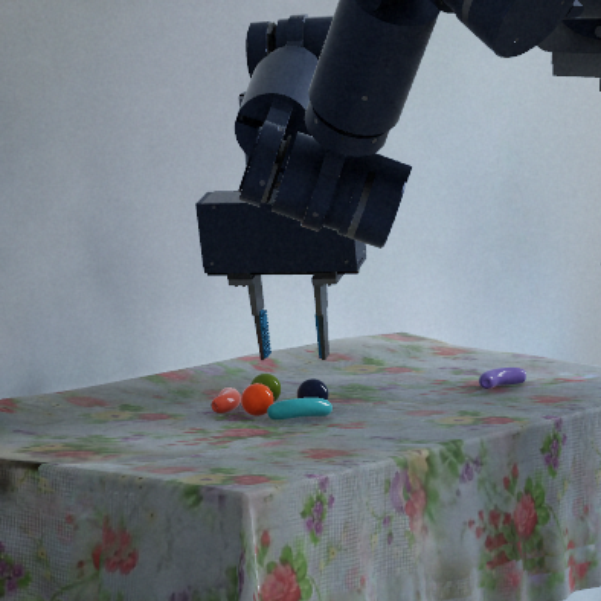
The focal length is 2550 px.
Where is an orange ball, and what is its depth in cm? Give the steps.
Pixel: (252, 404)
Edge pixels: (257, 383), (257, 416)
Apparent size = 416 - 383 = 33 px
Actual size ≈ 3.3 cm
Distance from the camera = focal length × actual size / apparent size = 2550 × 3.3 / 33 = 255.0 cm
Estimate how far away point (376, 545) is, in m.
2.332
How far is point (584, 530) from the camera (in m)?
2.635
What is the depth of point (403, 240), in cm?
313.1
